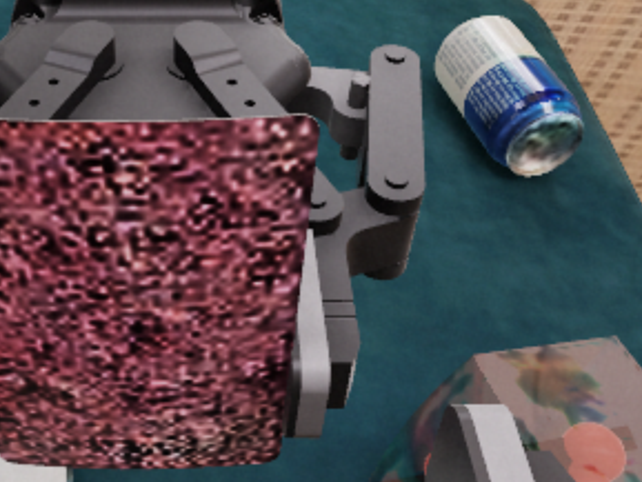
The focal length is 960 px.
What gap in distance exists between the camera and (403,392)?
51.2 cm

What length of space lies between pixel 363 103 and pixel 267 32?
0.109ft

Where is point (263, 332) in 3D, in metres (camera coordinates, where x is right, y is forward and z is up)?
(-0.010, 0.169, -0.016)

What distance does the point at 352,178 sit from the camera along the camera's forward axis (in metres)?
0.633

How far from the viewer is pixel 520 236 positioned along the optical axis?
2.147 feet

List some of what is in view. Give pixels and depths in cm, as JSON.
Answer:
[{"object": "playing card", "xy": [183, 221], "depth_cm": 14.8}]

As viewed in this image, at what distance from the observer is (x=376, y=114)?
0.226m

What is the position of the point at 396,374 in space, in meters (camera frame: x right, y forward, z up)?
(0.038, 0.519, -0.070)

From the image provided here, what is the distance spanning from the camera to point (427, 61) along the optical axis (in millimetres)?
788

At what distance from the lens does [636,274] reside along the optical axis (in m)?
0.671

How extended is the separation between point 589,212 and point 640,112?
0.520 meters

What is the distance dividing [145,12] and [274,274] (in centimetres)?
11.8

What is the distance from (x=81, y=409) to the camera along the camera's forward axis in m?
0.178

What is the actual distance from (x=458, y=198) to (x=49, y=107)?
1.562 ft

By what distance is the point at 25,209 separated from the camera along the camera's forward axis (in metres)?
0.143
